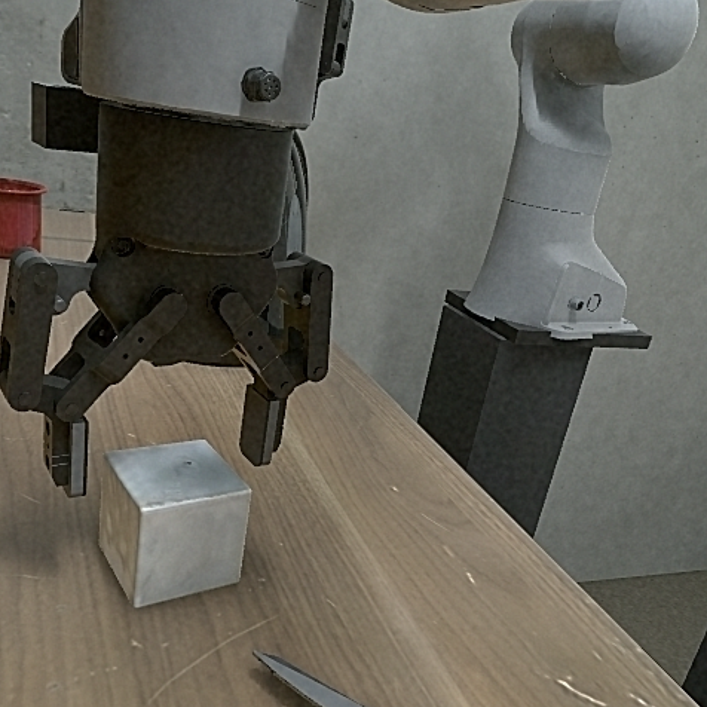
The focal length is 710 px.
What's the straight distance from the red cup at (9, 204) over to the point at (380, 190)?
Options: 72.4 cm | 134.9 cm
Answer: 72.4 cm
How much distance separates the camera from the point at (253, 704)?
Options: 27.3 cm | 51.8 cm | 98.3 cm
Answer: 27.3 cm
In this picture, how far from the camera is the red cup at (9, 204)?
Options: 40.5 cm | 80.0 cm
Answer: 80.0 cm
